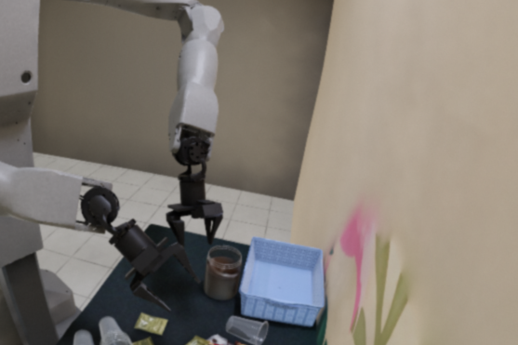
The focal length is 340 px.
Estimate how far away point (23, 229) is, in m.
0.829
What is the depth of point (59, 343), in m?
0.668
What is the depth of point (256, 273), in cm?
99.4
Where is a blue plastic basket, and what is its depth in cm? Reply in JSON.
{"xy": [279, 274], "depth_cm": 100.2}
